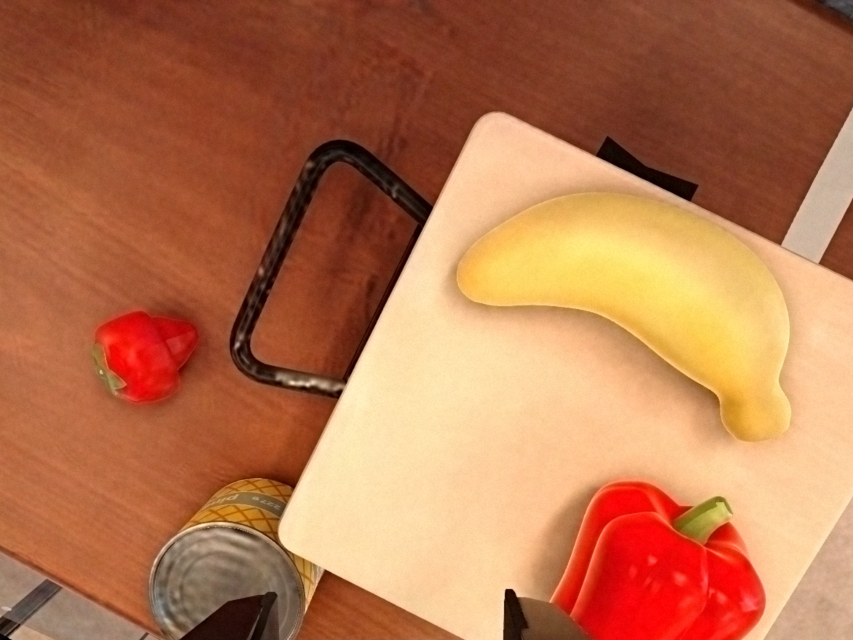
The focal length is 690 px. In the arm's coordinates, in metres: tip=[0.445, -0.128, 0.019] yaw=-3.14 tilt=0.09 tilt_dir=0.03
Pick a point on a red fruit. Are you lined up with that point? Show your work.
Red fruit: at (154, 356)
Where the gripper would land: (409, 527)
Error right in the picture ~ -0.111 m
Error up in the picture ~ 0.040 m
Picture right, in the arm's axes = (cos(yaw), sin(yaw)) = (cos(-3.14), sin(-3.14)) = (-1.000, -0.002)
Picture up, in the arm's axes = (-sin(yaw), cos(yaw)) = (0.002, -1.000)
Move = error right * picture right + error up * picture up = -0.111 * (-1.000, -0.002) + 0.040 * (0.002, -1.000) = (0.111, -0.040) m
New position = tip + move = (0.445, -0.128) + (0.111, -0.040) = (0.556, -0.168) m
Length of the move = sqrt(0.111**2 + (-0.040)**2) = 0.118 m
Lined up (within 0.02 m)? 0.118 >= 0.02, so no
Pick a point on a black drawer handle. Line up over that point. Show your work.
Black drawer handle: at (288, 224)
Where the gripper would land: (409, 527)
Error right in the picture ~ -0.051 m
Error up in the picture ~ 0.093 m
Picture right, in the arm's axes = (cos(yaw), sin(yaw)) = (cos(-3.14), sin(-3.14)) = (-1.000, -0.002)
Picture up, in the arm's axes = (-sin(yaw), cos(yaw)) = (0.002, -1.000)
Move = error right * picture right + error up * picture up = -0.051 * (-1.000, -0.002) + 0.093 * (0.002, -1.000) = (0.051, -0.093) m
New position = tip + move = (0.445, -0.128) + (0.051, -0.093) = (0.496, -0.221) m
Length of the move = sqrt(0.051**2 + (-0.093)**2) = 0.106 m
Lined up before moving (within 0.02 m)? 0.106 >= 0.02, so no
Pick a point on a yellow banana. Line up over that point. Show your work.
Yellow banana: at (649, 294)
Where the gripper would land: (409, 527)
Error right in the picture ~ 0.061 m
Error up in the picture ~ 0.076 m
Picture right, in the arm's axes = (cos(yaw), sin(yaw)) = (cos(-3.14), sin(-3.14)) = (-1.000, -0.002)
Picture up, in the arm's axes = (-sin(yaw), cos(yaw)) = (0.002, -1.000)
Move = error right * picture right + error up * picture up = 0.061 * (-1.000, -0.002) + 0.076 * (0.002, -1.000) = (-0.061, -0.076) m
New position = tip + move = (0.445, -0.128) + (-0.061, -0.076) = (0.384, -0.204) m
Length of the move = sqrt((-0.061)**2 + (-0.076)**2) = 0.097 m
Lined up before moving (within 0.02 m)? 0.097 >= 0.02, so no
